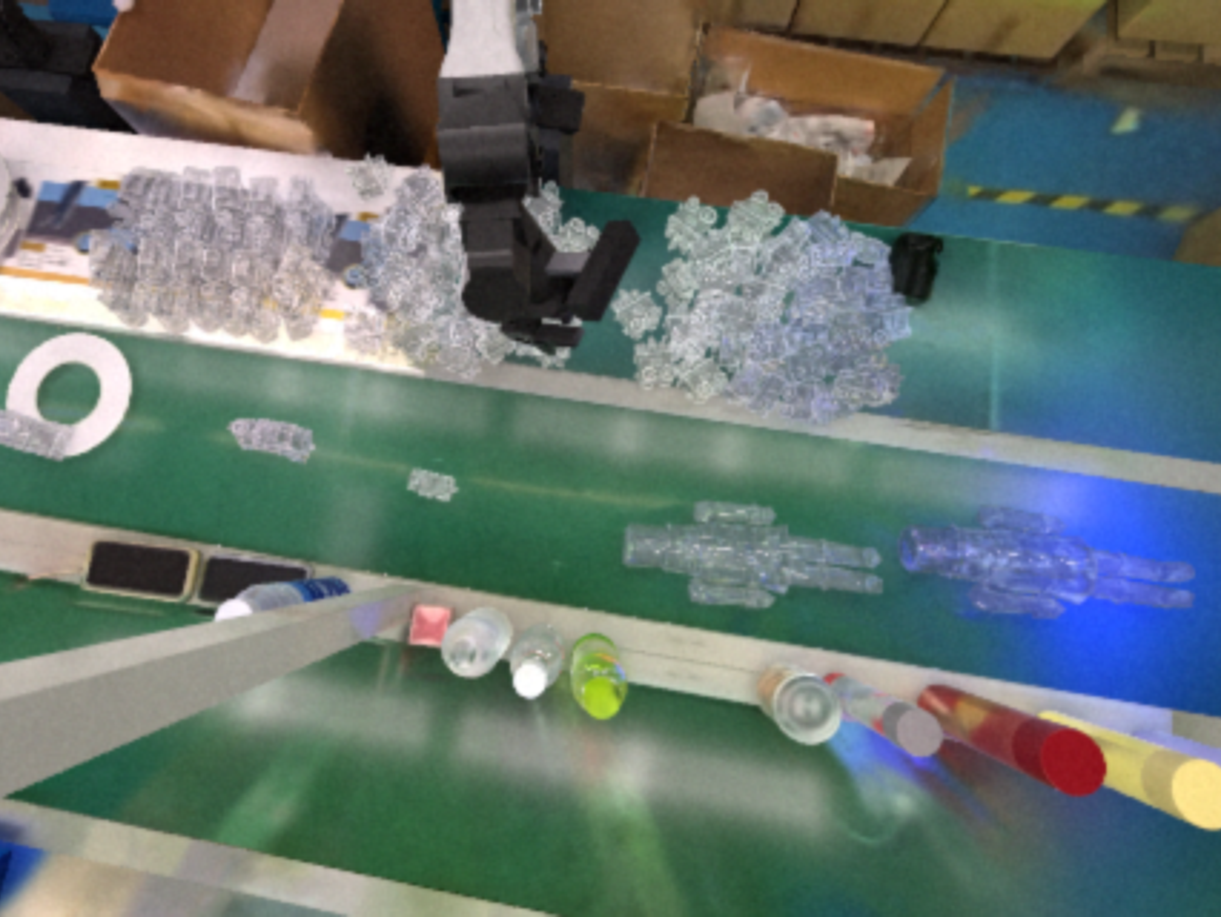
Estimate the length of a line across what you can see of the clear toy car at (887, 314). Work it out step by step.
Actual size ≈ 7.7 cm
Opposite edges: (887, 284), (887, 343)
Size in pixels = 343 − 284 = 59 px
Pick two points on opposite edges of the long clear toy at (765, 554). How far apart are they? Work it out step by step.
Actual size ≈ 32.6 cm
Opposite edges: (621, 554), (879, 554)
Size in pixels = 879 − 621 = 258 px
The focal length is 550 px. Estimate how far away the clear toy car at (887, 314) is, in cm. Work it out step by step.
Depth = focal length × actual size ÷ size in pixels = 550 × 7.7 ÷ 59 = 71.8 cm
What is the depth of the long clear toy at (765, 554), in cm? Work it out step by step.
Depth = focal length × actual size ÷ size in pixels = 550 × 32.6 ÷ 258 = 69.5 cm
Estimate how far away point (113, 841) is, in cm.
73.6
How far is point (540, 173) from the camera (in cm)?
43.7
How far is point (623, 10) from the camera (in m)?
1.377
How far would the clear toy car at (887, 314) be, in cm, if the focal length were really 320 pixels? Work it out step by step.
Depth = focal length × actual size ÷ size in pixels = 320 × 7.7 ÷ 59 = 41.8 cm
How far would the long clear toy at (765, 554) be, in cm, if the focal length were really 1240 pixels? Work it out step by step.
Depth = focal length × actual size ÷ size in pixels = 1240 × 32.6 ÷ 258 = 156.7 cm
